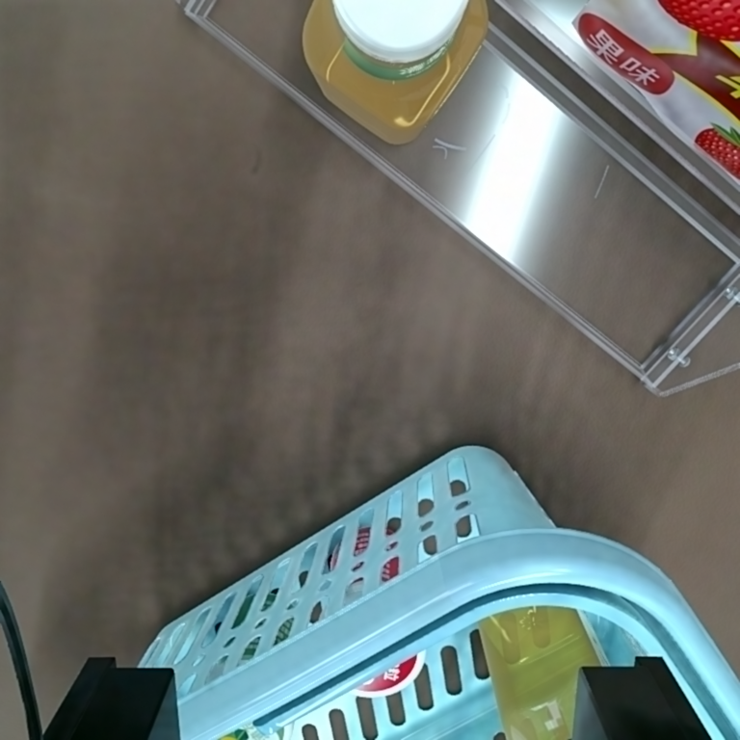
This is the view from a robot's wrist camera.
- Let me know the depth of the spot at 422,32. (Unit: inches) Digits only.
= 7.1
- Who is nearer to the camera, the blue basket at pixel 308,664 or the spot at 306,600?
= blue basket at pixel 308,664
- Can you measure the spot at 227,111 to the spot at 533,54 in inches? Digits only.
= 6.2
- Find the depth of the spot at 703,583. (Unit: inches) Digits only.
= 16.5
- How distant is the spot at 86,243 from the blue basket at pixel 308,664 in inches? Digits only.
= 10.1
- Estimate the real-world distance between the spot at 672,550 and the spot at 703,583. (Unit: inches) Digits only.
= 1.3
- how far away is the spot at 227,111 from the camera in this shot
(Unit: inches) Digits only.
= 13.7
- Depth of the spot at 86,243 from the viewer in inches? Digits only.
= 14.4
